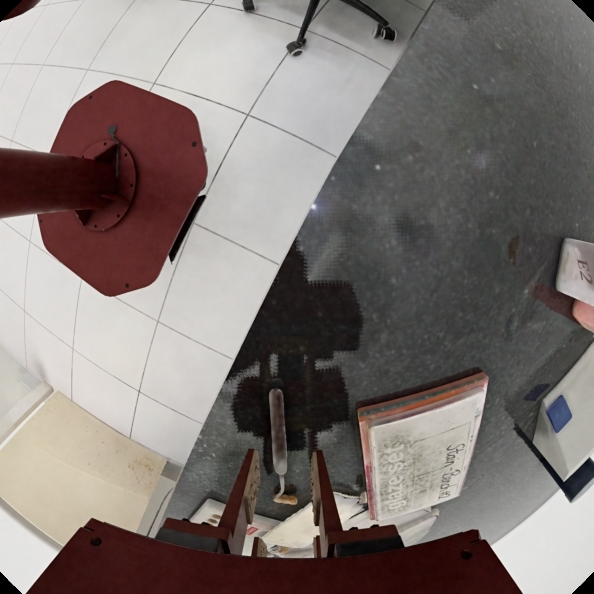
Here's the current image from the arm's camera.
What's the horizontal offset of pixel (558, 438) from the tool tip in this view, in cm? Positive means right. 24.3
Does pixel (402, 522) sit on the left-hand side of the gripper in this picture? Nope
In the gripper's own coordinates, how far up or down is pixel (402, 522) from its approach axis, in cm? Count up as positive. -13.7
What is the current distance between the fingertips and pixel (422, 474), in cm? 11.7
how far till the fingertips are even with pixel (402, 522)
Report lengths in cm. 5.6
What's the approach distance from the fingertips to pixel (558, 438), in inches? 0.2
